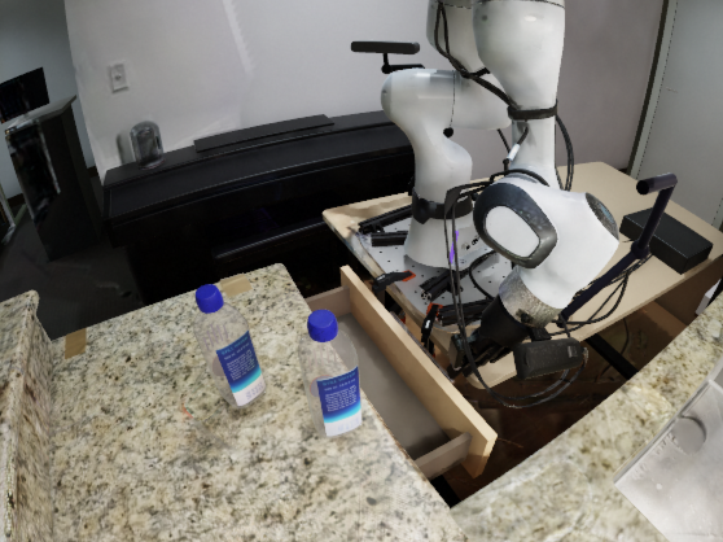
How far from the bottle at (325, 362) is the translucent grey domed cylinder at (145, 138), in inches? Round it. Spell it out.
Fifty-five inches
please estimate depth for the translucent grey domed cylinder
[inches] Round it. Spell it out.
Fifty inches
Estimate the camera's range to the bottle at (325, 362). [inches] Round it. Spell it out.
Sixteen inches
1 inch: is the bottle at (325, 362) wider than that? Yes or no?
Yes
